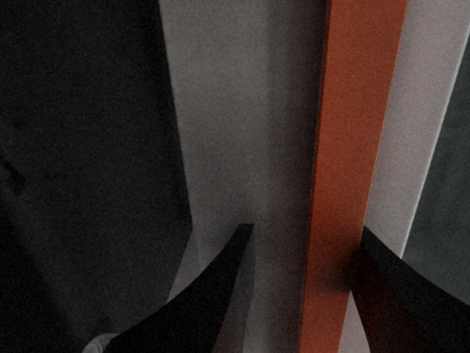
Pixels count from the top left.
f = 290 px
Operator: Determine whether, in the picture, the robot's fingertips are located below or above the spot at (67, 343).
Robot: above
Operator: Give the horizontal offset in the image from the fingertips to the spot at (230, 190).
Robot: left 2.9 centimetres
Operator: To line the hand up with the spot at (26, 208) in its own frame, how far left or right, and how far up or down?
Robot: left 28.7 centimetres, then down 9.0 centimetres
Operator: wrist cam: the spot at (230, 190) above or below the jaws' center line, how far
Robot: up 2.3 centimetres
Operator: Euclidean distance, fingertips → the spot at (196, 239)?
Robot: 4.8 centimetres
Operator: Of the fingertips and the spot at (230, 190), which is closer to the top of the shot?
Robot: the spot at (230, 190)
